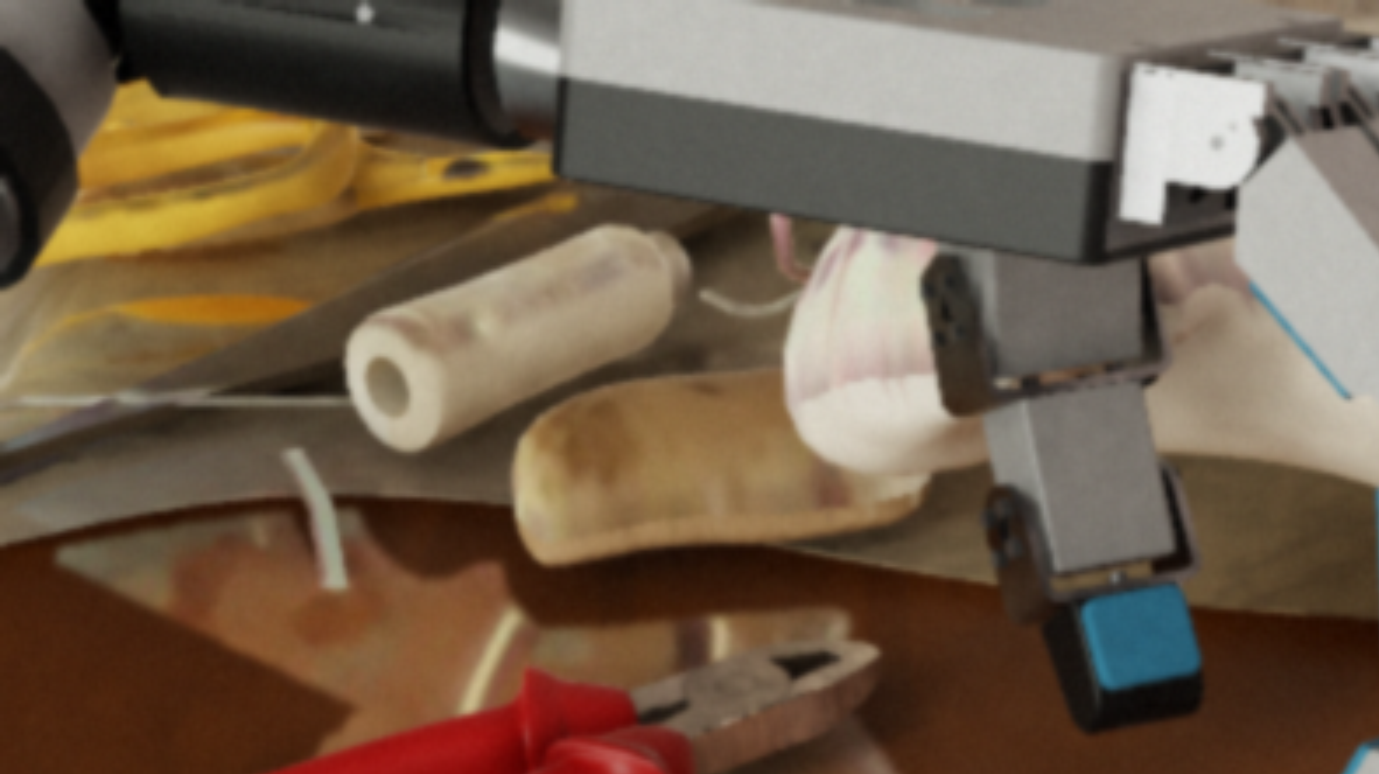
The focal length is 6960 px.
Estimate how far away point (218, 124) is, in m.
1.591
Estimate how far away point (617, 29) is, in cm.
124.9
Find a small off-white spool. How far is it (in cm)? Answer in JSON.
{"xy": [607, 271], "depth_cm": 152.0}
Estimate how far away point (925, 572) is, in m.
1.458
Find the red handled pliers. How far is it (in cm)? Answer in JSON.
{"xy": [495, 772], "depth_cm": 136.0}
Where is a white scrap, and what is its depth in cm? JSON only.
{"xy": [316, 506], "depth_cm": 147.4}
